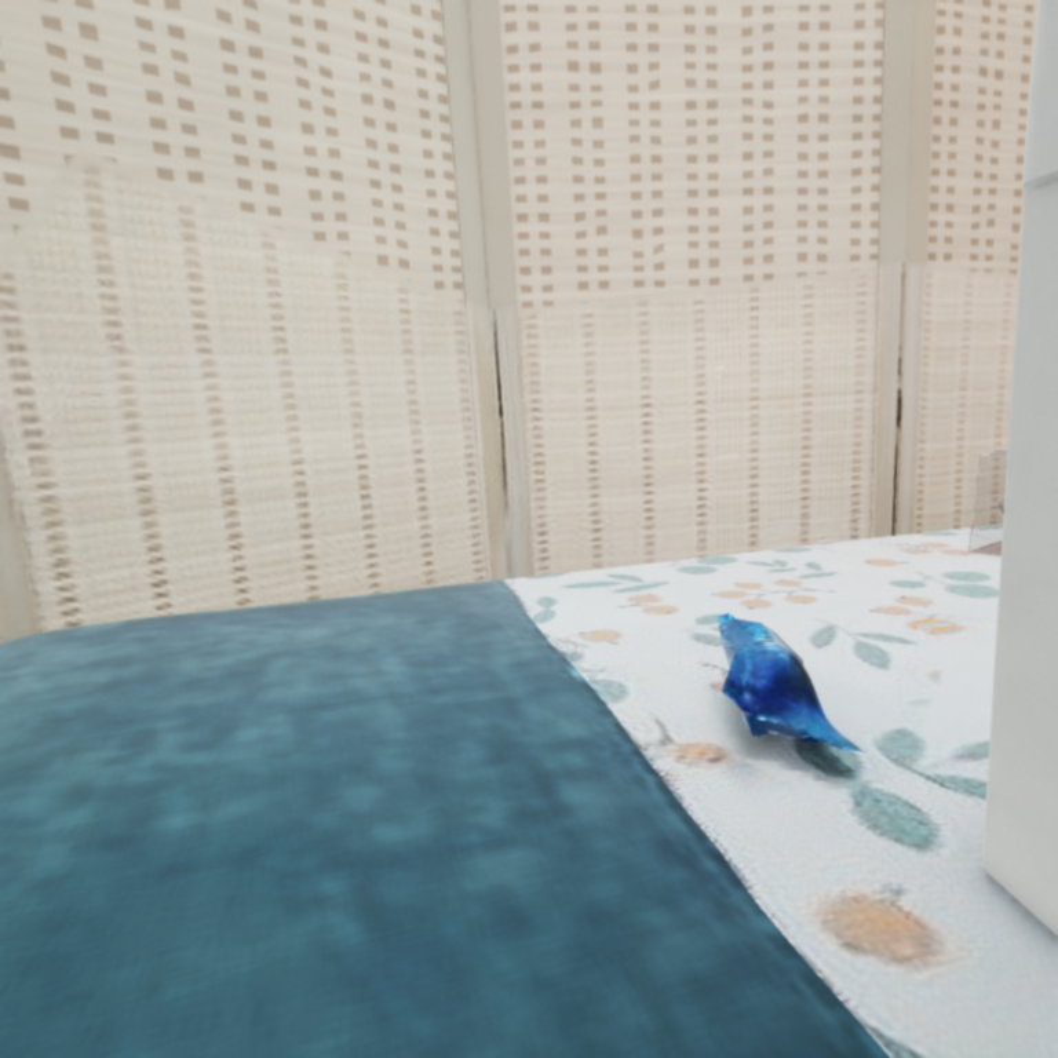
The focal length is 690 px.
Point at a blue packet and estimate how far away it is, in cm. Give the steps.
Position in the image: (752, 650)
Opposite edges: (744, 716), (807, 673)
Apparent span = sqrt((807 - 744)^2 + (716 - 673)^2) = 76 px
Real span ≈ 3.1 cm
Depth = focal length * real span / apparent span = 690 * 3.1 / 76 = 28.1 cm
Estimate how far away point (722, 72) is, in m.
0.77
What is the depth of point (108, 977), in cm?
18.0
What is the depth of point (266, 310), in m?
0.64
